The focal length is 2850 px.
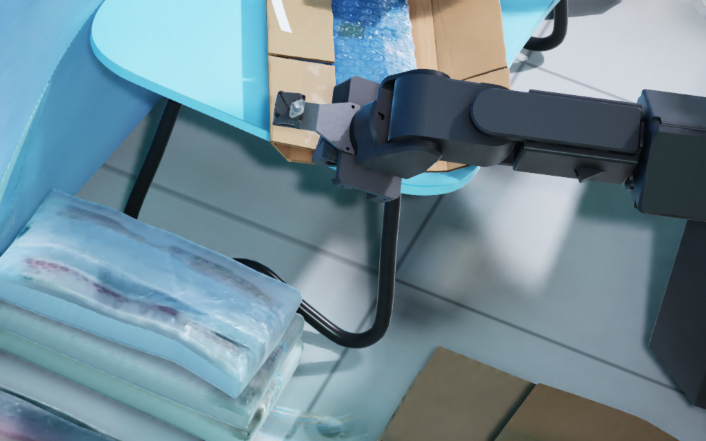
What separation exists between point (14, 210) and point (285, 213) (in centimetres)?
31.7

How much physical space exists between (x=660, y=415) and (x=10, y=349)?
0.65m

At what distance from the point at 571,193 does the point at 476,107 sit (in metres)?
0.63

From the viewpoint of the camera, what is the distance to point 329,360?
9.295 ft

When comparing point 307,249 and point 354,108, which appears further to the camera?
point 307,249

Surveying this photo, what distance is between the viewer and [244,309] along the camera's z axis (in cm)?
270.9

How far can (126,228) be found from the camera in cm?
277.3

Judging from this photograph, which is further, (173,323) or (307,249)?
(307,249)

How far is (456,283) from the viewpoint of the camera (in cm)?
294.2

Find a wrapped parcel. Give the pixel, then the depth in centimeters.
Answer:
[213,309], 269.4 centimeters

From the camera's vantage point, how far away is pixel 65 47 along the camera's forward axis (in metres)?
2.76

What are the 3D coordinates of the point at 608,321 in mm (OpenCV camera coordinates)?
(263, 104, 2934)

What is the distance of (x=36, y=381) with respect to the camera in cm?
275.3

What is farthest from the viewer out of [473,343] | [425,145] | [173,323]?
[473,343]

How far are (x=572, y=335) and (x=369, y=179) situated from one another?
44.4cm

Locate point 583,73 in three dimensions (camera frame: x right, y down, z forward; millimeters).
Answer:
(261, -167, 3230)

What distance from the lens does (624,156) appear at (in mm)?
2472

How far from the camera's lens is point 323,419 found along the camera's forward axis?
277.2 centimetres
